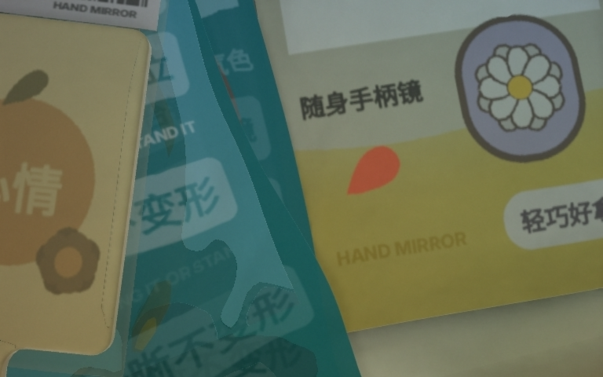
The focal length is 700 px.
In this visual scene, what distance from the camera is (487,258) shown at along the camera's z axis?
217 millimetres

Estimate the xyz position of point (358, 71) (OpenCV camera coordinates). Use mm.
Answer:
(18, -37, 221)

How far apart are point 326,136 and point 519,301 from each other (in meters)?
0.079

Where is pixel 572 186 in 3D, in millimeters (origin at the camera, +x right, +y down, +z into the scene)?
(85, -1, 220)

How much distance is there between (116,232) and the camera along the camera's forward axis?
19.2cm

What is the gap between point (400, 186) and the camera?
0.713 feet

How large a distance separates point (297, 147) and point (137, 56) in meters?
0.056

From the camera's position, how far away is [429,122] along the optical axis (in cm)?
21.9

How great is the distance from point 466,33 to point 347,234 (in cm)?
7.4

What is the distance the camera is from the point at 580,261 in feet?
0.721

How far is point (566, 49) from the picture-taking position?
0.223 m

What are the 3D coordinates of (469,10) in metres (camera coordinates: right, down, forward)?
(0.053, -0.057, 0.223)

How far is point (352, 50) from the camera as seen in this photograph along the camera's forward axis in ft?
0.726

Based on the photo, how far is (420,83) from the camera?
0.221 metres

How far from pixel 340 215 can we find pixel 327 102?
36 mm

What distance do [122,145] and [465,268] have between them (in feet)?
0.358

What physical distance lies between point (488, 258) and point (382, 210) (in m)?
0.036

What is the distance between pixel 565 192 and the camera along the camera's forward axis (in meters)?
0.220
